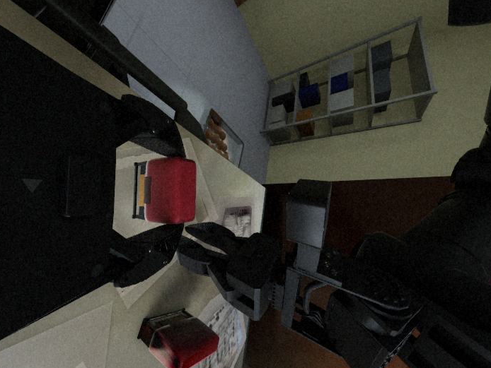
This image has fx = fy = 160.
the red stamp at 182,345 offset from gripper (L/R): left by 0.3 cm
the red stamp at 182,345 along-axis offset from the jaw tips: 0.8 cm
EE vertical move in image to aim at the red stamp at 182,345: down
